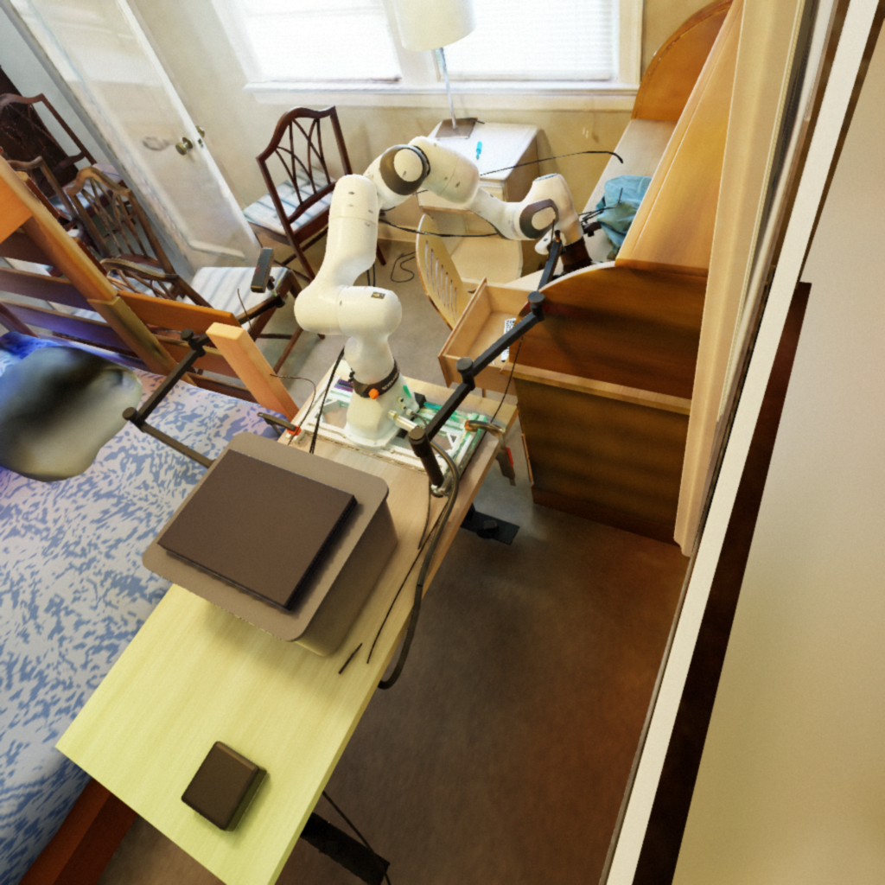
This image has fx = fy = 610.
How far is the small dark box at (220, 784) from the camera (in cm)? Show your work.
Physical size ≈ 12.6 cm
Edges: (197, 770), (250, 803)
Size in the image = sqrt((250 - 197)^2 + (803 - 770)^2) = 62 px
Depth = focal length * physical size / size in the image = 610 * 12.6 / 62 = 124.0 cm
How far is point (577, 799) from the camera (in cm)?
174.8
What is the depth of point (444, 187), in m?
1.455
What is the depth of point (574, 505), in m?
2.184
